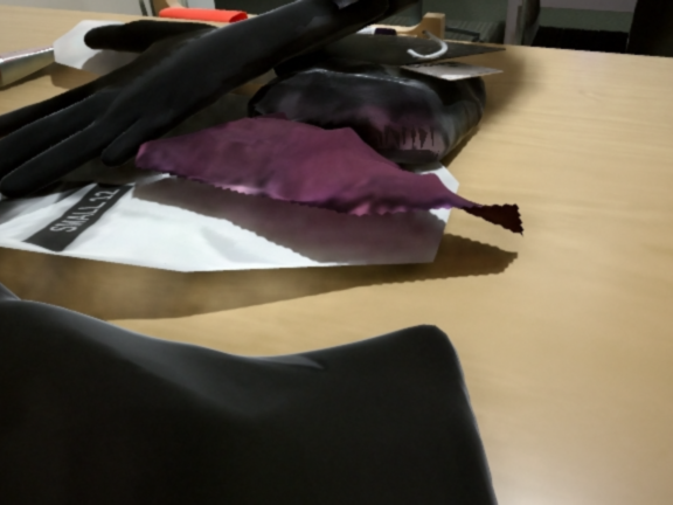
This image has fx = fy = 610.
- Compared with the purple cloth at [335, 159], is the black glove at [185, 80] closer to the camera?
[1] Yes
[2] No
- [2]
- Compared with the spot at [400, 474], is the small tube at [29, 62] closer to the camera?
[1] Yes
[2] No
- [2]
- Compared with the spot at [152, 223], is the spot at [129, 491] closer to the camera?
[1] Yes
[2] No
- [1]
